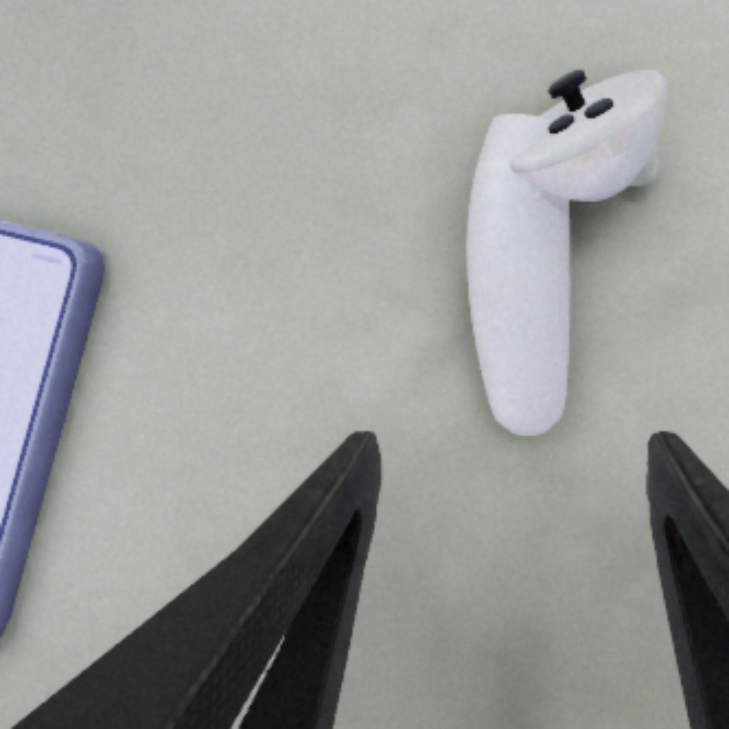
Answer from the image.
Estimate the distance from the camera to the white vr controller seen at <517, 239>. (Unit: centimetres) Digits only.
12.4

Say the depth of the spot at <12, 449>. (Unit: centimetres) Digits only.
22.8

i need the depth for the spot at <548, 316>
(Unit: centimetres) Digits only.
12.9

Between the white vr controller seen at <517, 239> and the spot at <519, 143>, what's the distance (centimetres)? Digits only.
3.1

the depth at the spot at <44, 399> (centimetres)? Digits only.
22.0

Along the viewing direction, how far away is the spot at <519, 143> (centimetres)? Digits only.
11.9

What is the distance between the camera and the spot at <502, 283> (centimetres)? Digits only.
13.0

How far does the spot at <679, 484> lie from the point of view of this shot (centimetres)? Digits only.
7.0

